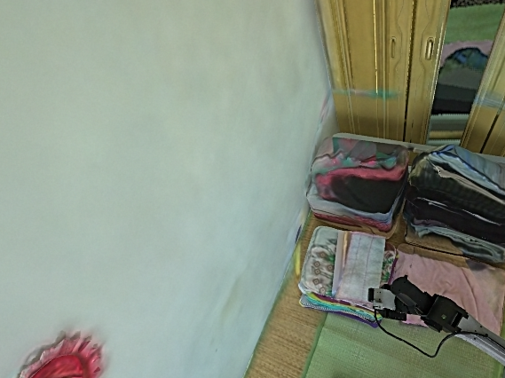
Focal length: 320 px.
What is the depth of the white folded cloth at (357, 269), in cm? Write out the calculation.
Physical size: about 25.7 cm
Endpoints: (353, 301), (362, 232)
Size in pixels = sqrt((362 - 353)^2 + (301 - 232)^2) = 70 px
Distance = focal length * physical size / size in pixels = 320 * 25.7 / 70 = 117.5 cm
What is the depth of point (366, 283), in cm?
112.2
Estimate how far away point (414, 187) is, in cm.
122.2
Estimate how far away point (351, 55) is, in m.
1.136
